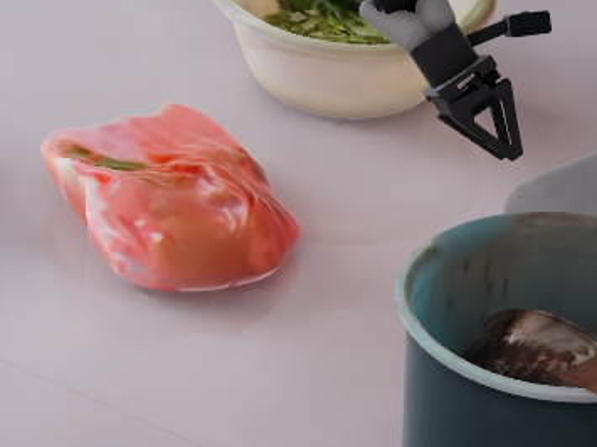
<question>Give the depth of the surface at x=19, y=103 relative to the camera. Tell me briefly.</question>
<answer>Depth: 5.24 m.</answer>
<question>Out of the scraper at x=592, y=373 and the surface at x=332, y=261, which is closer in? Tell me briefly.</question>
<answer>Going with the scraper at x=592, y=373.</answer>
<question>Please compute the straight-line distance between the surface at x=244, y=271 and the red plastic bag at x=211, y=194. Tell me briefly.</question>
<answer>About 0.10 m, straight-line.</answer>
